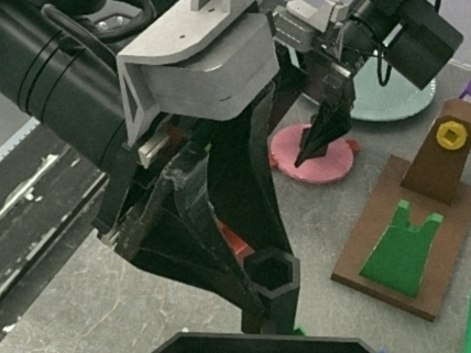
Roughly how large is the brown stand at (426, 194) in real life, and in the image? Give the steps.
Actual size ≈ 24.6 cm
Opposite edges: (381, 301), (466, 101)
Apparent size = √((466 − 381)² + (301 − 101)²) = 217 px
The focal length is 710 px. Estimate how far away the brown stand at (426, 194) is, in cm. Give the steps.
Distance = focal length × actual size ÷ apparent size = 710 × 24.6 ÷ 217 = 80.5 cm
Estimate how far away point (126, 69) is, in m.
0.28
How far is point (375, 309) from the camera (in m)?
0.77
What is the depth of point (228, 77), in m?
0.27
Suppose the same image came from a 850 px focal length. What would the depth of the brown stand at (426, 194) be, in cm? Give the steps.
Distance = focal length × actual size ÷ apparent size = 850 × 24.6 ÷ 217 = 96.4 cm
